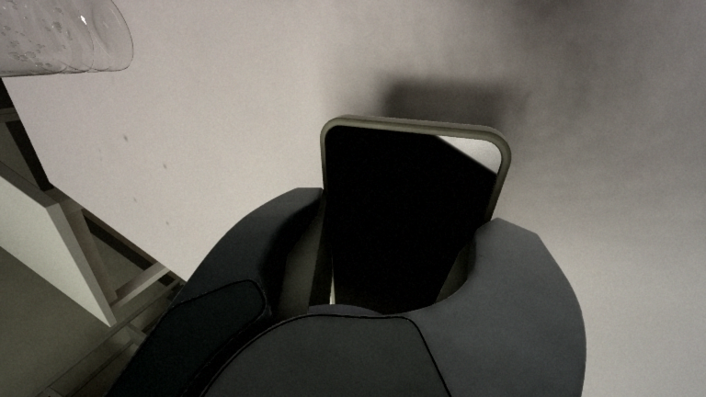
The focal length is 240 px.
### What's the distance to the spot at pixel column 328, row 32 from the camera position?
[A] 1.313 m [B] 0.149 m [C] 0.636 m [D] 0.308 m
B

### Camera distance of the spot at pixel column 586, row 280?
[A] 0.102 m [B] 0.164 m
B

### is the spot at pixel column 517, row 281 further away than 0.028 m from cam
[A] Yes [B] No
A

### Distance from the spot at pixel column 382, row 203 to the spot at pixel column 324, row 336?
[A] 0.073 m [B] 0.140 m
A

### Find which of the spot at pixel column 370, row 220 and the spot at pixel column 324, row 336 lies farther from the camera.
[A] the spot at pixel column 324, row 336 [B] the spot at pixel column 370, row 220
B

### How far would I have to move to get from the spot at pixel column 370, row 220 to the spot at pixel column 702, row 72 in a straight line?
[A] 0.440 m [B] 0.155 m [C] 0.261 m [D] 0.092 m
B

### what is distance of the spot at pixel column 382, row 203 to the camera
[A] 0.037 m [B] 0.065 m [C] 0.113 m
C

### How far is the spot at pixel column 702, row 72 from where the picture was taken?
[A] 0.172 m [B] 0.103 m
B

